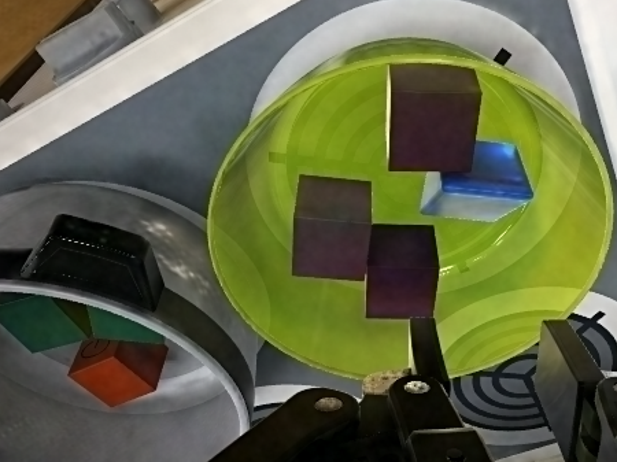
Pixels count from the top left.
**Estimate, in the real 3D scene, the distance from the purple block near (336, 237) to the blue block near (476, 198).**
4.7 cm.

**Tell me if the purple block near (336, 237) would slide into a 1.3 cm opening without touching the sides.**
Nope.

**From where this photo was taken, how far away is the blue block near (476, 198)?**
19.0 cm.

